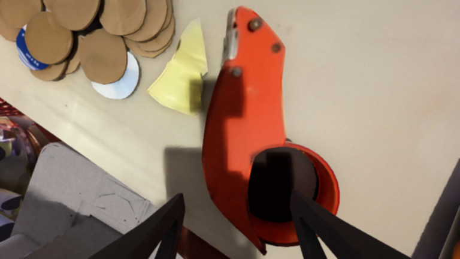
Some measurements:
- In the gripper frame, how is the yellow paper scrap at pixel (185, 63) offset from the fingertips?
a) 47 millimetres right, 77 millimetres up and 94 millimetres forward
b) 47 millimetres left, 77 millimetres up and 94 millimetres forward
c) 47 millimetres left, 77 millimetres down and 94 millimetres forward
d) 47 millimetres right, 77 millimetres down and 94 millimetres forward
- b
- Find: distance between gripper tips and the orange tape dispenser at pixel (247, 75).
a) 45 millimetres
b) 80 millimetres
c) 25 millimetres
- b
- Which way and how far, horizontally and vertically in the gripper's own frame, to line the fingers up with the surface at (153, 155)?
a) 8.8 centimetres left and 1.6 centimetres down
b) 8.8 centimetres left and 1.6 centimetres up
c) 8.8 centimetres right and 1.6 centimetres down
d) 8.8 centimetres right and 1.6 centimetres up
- a
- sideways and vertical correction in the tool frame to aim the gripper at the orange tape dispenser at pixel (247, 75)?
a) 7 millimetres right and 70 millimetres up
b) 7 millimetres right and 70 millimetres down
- a
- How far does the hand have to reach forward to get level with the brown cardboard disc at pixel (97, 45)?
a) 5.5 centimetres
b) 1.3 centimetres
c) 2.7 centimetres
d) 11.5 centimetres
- d
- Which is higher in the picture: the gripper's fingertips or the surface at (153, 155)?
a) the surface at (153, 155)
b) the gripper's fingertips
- a
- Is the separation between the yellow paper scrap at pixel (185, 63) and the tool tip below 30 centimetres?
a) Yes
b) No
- a
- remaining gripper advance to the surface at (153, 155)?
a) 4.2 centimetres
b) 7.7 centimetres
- b
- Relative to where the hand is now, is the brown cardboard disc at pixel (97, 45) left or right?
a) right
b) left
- b
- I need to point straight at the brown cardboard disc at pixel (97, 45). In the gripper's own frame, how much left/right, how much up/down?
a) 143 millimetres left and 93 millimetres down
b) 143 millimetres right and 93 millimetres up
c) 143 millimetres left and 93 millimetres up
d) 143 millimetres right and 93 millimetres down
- c
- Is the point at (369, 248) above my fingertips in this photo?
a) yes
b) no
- b
